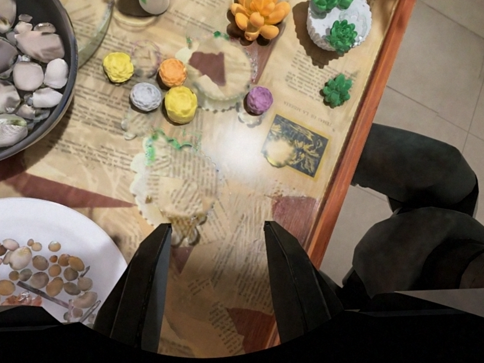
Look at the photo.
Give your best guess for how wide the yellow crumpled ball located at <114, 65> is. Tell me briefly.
Close to 1.0 in.

